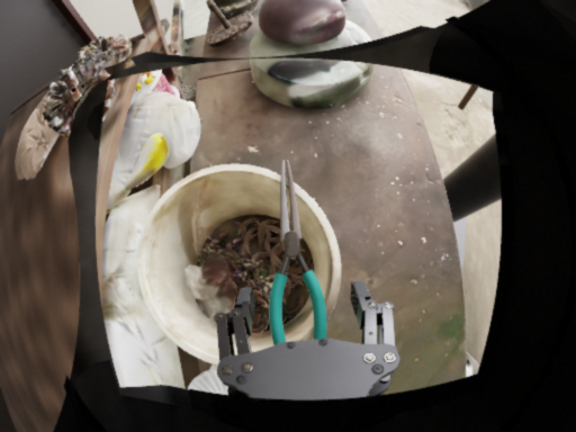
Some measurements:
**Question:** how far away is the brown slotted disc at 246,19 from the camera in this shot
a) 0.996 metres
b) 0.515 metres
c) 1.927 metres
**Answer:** b

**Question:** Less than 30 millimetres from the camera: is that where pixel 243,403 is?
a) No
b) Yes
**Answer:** b

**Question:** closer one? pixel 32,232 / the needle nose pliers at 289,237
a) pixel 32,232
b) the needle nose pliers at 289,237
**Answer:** b

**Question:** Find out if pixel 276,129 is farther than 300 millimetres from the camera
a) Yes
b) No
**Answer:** a

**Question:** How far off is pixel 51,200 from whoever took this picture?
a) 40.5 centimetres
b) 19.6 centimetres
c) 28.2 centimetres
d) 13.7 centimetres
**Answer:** c

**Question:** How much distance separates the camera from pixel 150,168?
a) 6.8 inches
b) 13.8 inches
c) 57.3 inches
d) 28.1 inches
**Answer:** b

